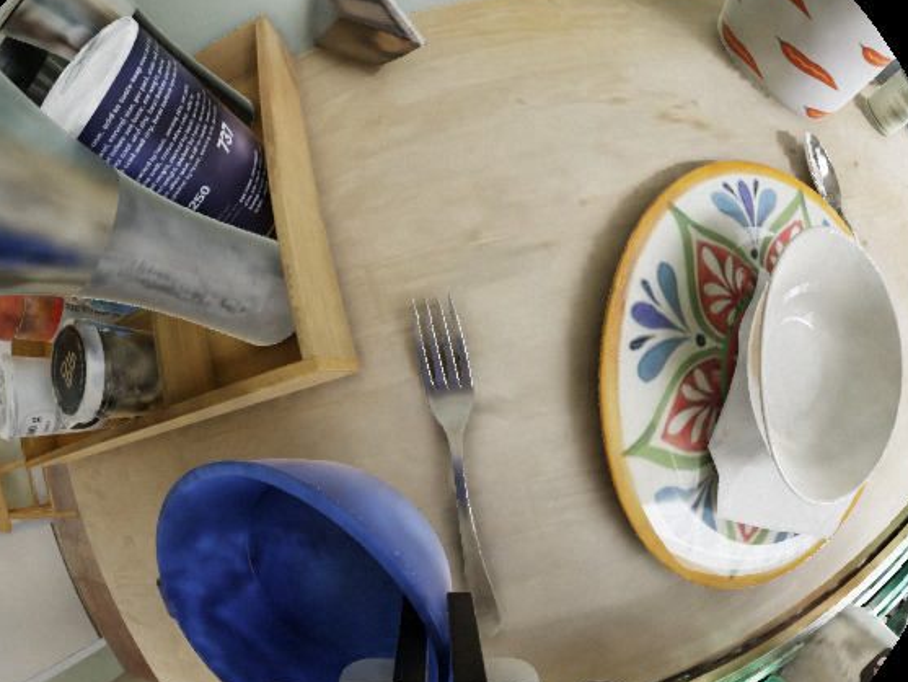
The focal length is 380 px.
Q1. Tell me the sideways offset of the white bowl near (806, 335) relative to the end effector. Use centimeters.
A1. 22.7 to the right

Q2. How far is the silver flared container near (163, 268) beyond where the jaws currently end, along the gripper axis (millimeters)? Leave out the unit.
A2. 15

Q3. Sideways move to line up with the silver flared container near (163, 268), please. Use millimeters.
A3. 94 to the left

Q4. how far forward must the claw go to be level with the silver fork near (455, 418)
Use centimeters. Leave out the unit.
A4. 9.7

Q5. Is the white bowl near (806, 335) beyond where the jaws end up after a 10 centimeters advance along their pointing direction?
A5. no

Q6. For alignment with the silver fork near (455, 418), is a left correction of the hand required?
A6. no

